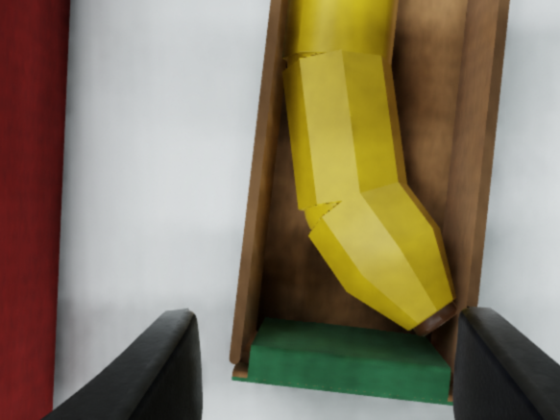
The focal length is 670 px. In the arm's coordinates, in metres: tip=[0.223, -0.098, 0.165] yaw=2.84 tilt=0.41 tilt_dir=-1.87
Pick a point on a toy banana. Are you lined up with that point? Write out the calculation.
Toy banana: at (395, 249)
Spot straight below the gripper: (320, 303)
Gap right in the image ≈ 0.016 m
Gap up in the image ≈ 0.016 m
Image right, in the arm's axes = (cos(yaw), sin(yaw)) = (cos(2.84), sin(2.84)) = (-0.955, 0.297)
Image up, in the arm's axes = (-sin(yaw), cos(yaw)) = (-0.297, -0.955)
Move = gap right × image right + gap up × image up = 0.016 × (-0.955, 0.297) + 0.016 × (-0.297, -0.955) = (-0.020, -0.011) m
Goal = tip + move = (0.223, -0.098) + (-0.020, -0.011) = (0.203, -0.109) m
Length of the move = √((-0.020)² + (-0.011)²) = 0.023 m
Lined up (within 0.02 m)? 0.023 ≥ 0.02, so no
